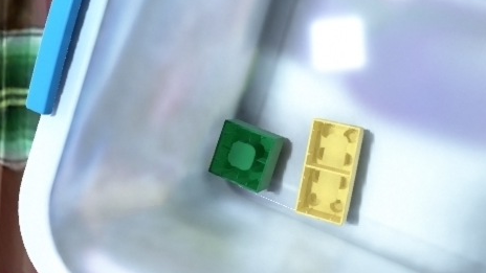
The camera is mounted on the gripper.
<question>How far away does the green square block near 242,159 sit from the point where this was shot? [cm] Number only.</question>
<answer>24.0</answer>
<question>What gripper opening do I need for the yellow block near 334,156? [cm] Number only.</question>
<answer>2.3</answer>
<question>Please estimate the real-world length of the yellow block near 334,156, taking its longest visible dimension. [cm] Number only.</question>
<answer>4.5</answer>
<question>i wonder if the green square block near 242,159 is wider than 1 cm
Answer yes or no.</question>
<answer>Yes.</answer>
<question>The yellow block near 334,156 is how far from the camera? [cm] Number only.</question>
<answer>23.5</answer>
<question>What is the true 3D distance from the yellow block near 334,156 to the green square block near 242,159? [cm] Number only.</question>
<answer>4.4</answer>
